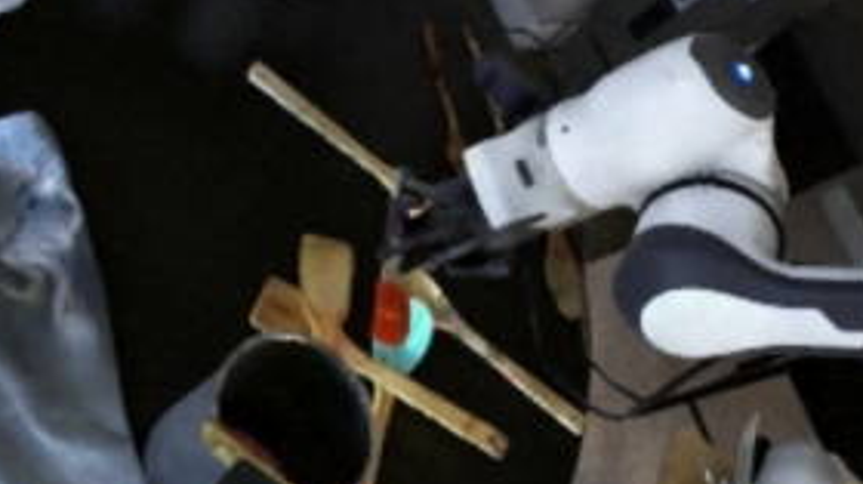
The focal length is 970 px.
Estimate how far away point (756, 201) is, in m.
0.661
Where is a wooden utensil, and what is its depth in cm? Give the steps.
Pixel: (420, 399)
Opposite edges: (336, 342), (505, 452)
Span in pixels = sqrt((505 - 336)^2 + (452 - 342)^2) = 202 px
True span ≈ 20.9 cm
Distance from the camera = focal length * true span / span in pixels = 970 * 20.9 / 202 = 100.4 cm
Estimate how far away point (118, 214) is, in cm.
89.9
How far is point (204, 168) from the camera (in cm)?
96.8
